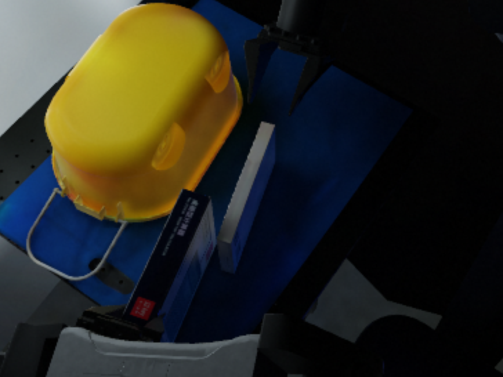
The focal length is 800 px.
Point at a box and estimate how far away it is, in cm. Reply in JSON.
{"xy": [249, 178], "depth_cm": 100.6}
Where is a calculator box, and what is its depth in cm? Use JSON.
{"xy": [169, 256], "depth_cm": 91.0}
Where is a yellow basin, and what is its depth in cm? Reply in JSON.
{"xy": [152, 118], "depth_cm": 99.8}
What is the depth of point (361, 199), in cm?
111.3
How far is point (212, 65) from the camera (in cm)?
105.2
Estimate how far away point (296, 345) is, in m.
0.569
